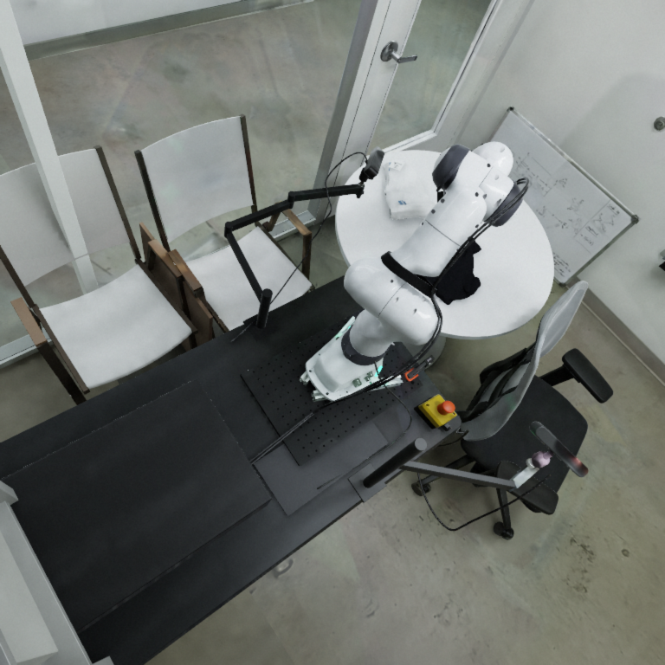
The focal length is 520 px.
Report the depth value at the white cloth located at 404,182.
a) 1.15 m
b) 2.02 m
b
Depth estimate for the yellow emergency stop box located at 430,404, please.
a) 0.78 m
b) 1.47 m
b
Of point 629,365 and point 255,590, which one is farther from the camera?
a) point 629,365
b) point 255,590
a
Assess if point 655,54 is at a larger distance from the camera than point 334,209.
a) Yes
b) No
b
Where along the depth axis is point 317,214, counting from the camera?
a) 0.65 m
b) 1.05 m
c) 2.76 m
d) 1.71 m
c
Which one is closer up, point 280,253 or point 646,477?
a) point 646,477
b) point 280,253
b
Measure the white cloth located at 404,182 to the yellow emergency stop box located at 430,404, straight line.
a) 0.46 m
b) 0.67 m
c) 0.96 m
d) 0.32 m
c
